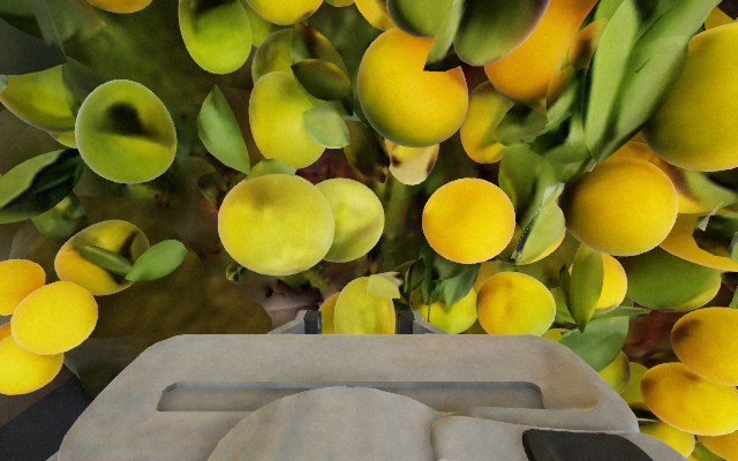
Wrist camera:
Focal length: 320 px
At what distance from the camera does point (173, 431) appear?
~10.0 centimetres
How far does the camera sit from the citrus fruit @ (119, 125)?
~18.5 centimetres
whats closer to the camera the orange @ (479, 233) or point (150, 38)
the orange @ (479, 233)
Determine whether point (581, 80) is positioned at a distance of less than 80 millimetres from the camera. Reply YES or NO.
NO
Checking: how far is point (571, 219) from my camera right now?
~18.1 centimetres
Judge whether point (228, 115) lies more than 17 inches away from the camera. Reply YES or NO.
NO
